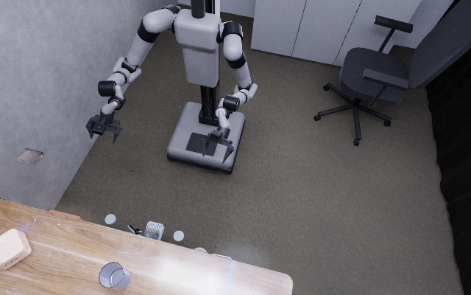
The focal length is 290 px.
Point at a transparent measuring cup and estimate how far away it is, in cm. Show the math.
Location: (122, 275)
Edges: (106, 287), (121, 266)
Apparent size = √((121 − 106)² + (287 − 266)²) = 26 px
Real size ≈ 8.0 cm
Depth = focal length × real size ÷ apparent size = 290 × 8.0 ÷ 26 = 89.2 cm
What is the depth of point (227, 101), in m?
1.216
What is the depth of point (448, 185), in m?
2.048
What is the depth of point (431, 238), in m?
1.961
